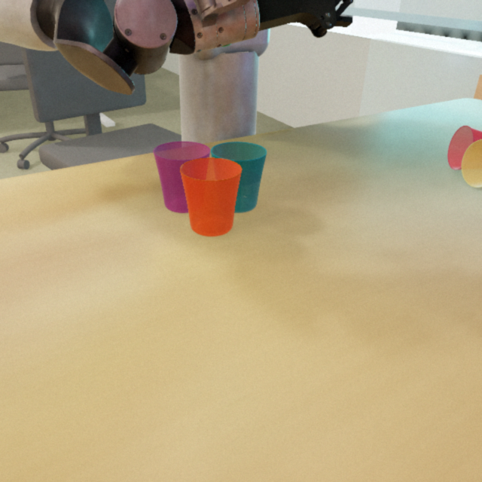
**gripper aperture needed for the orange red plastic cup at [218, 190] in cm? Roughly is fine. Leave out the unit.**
6

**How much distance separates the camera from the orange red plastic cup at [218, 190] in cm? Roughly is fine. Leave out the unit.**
53

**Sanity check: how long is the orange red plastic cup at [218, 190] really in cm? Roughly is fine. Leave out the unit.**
10

